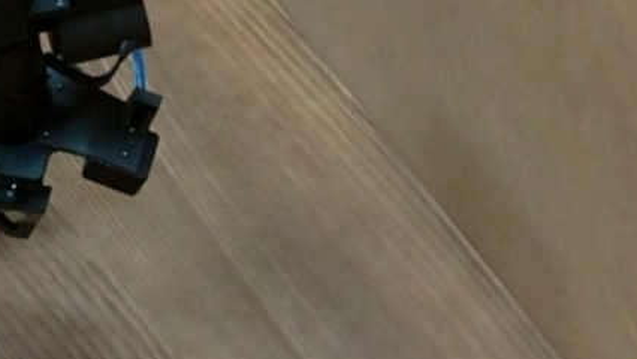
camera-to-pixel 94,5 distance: 2.9 m
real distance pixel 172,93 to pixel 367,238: 0.2 m
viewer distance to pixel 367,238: 3.3 m
